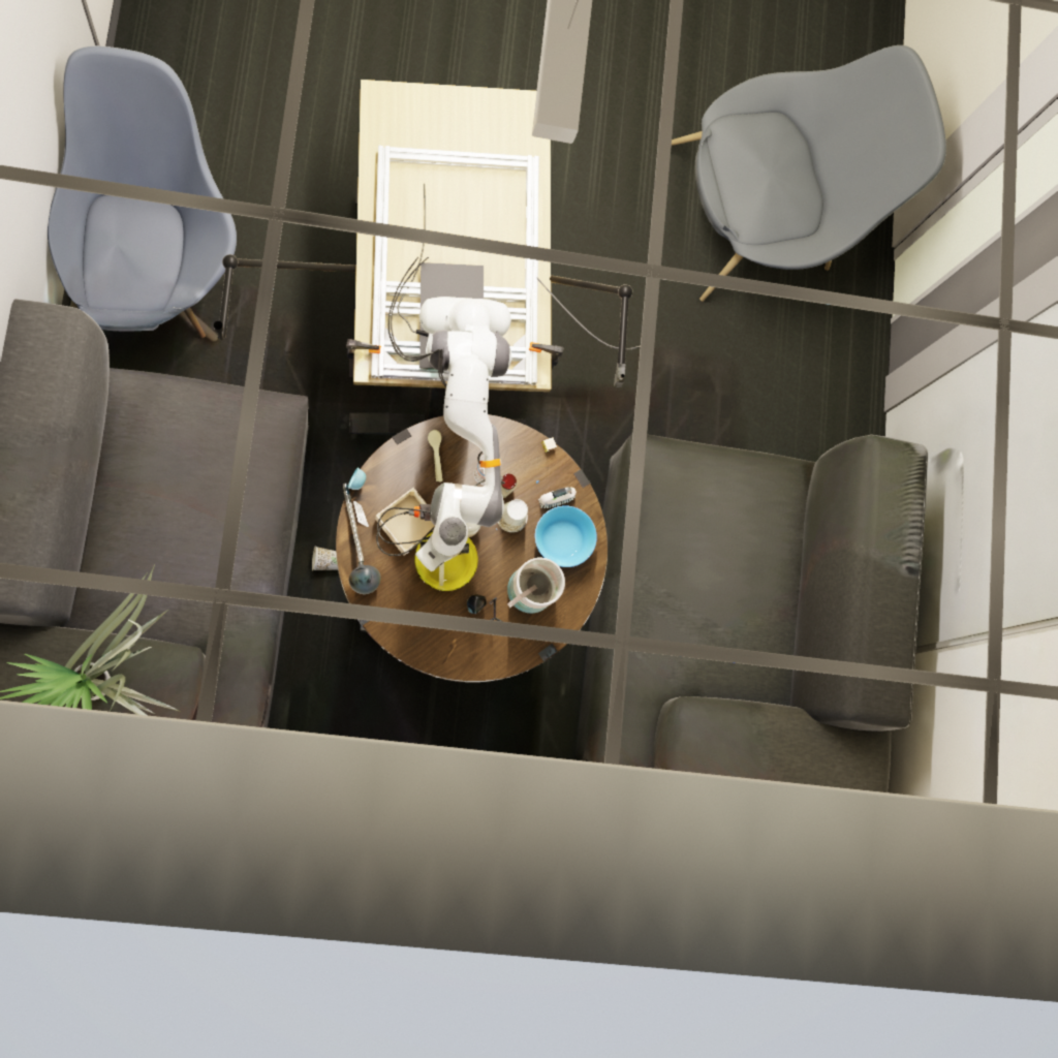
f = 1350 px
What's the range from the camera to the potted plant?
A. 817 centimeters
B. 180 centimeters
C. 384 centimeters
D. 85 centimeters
C.
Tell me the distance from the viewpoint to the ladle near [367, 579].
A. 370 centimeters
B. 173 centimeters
A.
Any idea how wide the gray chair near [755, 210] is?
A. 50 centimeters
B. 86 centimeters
B.
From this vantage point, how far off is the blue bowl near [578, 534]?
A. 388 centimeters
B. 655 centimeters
A.
